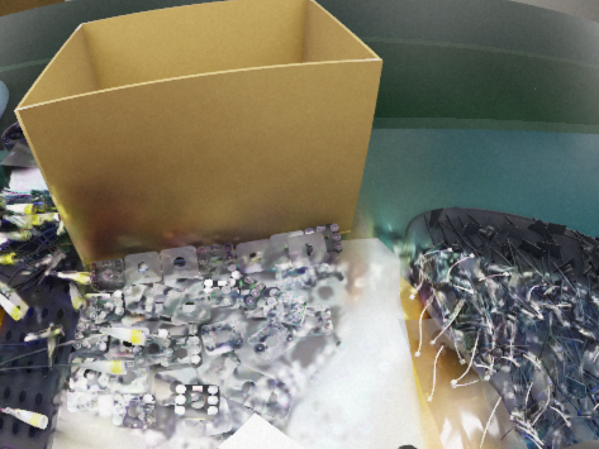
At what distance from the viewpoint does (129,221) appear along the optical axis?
1.368 ft

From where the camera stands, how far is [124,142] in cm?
34.1

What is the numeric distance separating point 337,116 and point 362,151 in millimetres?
61

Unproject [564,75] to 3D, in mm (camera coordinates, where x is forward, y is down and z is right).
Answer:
(1020, -452, 874)

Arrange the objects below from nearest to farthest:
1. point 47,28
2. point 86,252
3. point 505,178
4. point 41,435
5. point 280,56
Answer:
point 41,435 < point 86,252 < point 280,56 < point 505,178 < point 47,28

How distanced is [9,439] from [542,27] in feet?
6.846

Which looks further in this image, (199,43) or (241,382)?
(199,43)

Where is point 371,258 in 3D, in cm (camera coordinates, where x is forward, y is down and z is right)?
(51.1, 4.5, 9.5)

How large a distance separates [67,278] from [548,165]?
33.08 inches

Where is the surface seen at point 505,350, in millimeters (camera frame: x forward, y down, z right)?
(408, 150, 244)

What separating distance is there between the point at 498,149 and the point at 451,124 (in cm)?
11.0

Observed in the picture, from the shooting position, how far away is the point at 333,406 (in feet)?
1.241

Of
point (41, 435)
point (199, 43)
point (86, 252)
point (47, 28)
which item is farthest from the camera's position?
point (47, 28)

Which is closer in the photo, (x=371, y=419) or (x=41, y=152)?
(x=41, y=152)

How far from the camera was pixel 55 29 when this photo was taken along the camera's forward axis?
111.9cm

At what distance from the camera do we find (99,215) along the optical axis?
1.303 feet

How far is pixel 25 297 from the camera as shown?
1.318 feet

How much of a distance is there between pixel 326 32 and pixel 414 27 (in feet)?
2.819

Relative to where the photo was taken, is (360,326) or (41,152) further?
(360,326)

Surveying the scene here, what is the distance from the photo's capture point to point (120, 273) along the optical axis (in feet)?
1.443

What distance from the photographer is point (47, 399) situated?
1.067ft

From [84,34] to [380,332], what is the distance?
1.788 feet

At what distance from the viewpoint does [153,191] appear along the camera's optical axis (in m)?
0.396
